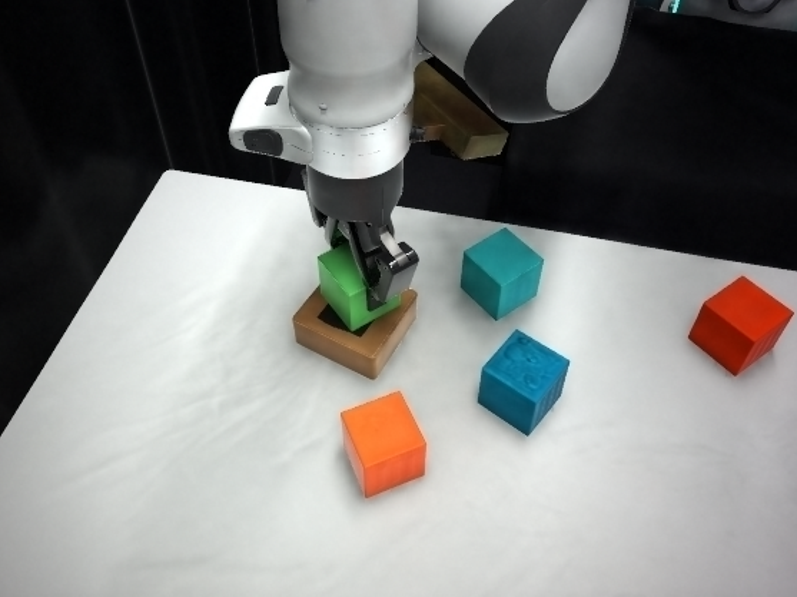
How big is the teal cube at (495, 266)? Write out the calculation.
Physical size ≈ 8.0 cm
Edges: (473, 244), (529, 300)
Size in the image = √((529 - 473)² + (300 - 244)²) = 79 px
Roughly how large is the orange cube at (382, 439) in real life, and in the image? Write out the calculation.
Physical size ≈ 7.5 cm
Edges: (368, 402), (401, 485)
Size in the image = √((401 - 368)² + (485 - 402)²) = 89 px
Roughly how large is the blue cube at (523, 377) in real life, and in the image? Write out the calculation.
Physical size ≈ 7.4 cm
Edges: (498, 416), (545, 346)
Size in the image = √((545 - 498)² + (416 - 346)²) = 84 px
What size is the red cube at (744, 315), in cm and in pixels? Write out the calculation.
Physical size ≈ 7.5 cm
Edges: (713, 359), (764, 290)
Size in the image = √((764 - 713)² + (359 - 290)²) = 86 px
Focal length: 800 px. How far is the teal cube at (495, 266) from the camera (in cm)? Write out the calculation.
Depth = focal length × physical size / size in the image = 800 × 8.0 / 79 = 81.0 cm
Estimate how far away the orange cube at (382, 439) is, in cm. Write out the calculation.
Depth = focal length × physical size / size in the image = 800 × 7.5 / 89 = 67.4 cm
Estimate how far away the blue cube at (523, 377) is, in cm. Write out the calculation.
Depth = focal length × physical size / size in the image = 800 × 7.4 / 84 = 70.5 cm
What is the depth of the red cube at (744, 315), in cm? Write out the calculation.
Depth = focal length × physical size / size in the image = 800 × 7.5 / 86 = 69.8 cm
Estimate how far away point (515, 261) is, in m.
0.750
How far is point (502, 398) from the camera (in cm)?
67.5
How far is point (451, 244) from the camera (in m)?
0.841
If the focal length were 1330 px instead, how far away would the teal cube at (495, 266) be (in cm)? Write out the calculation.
Depth = focal length × physical size / size in the image = 1330 × 8.0 / 79 = 134.7 cm
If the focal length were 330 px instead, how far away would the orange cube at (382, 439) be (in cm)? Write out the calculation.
Depth = focal length × physical size / size in the image = 330 × 7.5 / 89 = 27.8 cm
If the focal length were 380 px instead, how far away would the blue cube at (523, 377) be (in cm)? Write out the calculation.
Depth = focal length × physical size / size in the image = 380 × 7.4 / 84 = 33.5 cm
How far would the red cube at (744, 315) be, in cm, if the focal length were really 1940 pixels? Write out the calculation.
Depth = focal length × physical size / size in the image = 1940 × 7.5 / 86 = 169.2 cm
